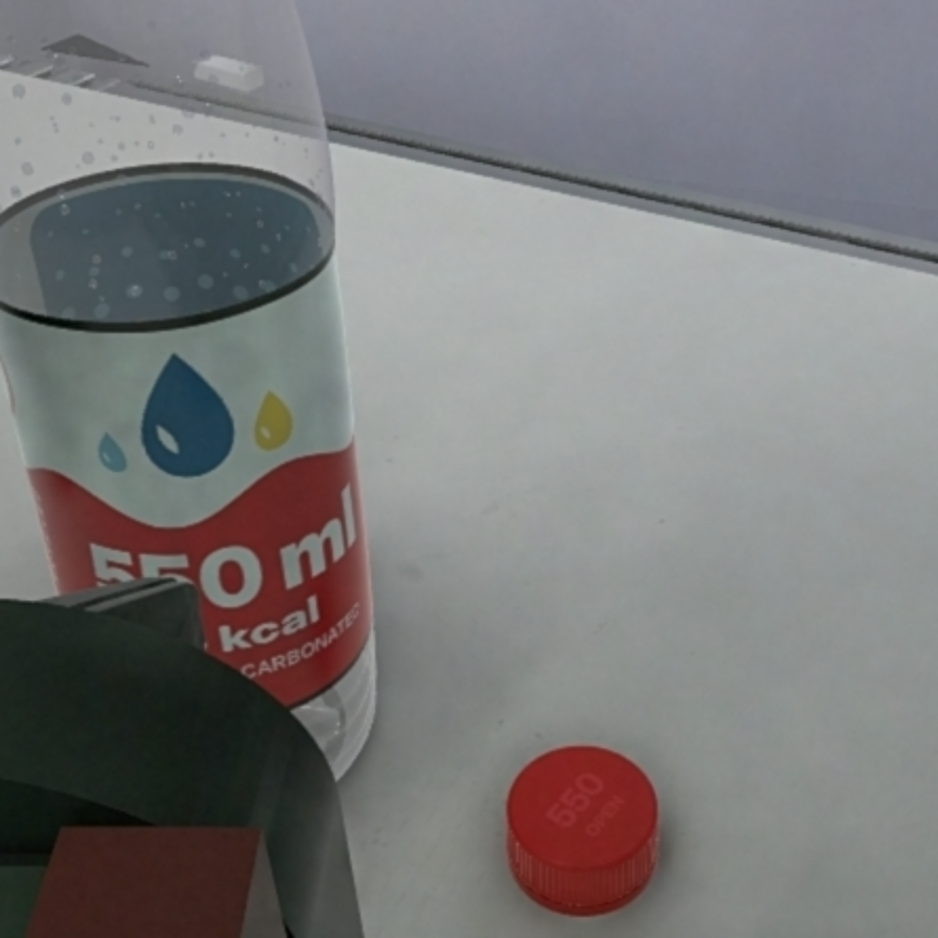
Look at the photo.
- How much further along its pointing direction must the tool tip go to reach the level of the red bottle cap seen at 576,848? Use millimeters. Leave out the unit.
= 52
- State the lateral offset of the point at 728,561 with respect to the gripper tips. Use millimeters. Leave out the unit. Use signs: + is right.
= +41
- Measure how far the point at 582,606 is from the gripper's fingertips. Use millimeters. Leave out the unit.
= 206
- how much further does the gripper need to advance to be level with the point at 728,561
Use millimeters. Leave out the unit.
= 149
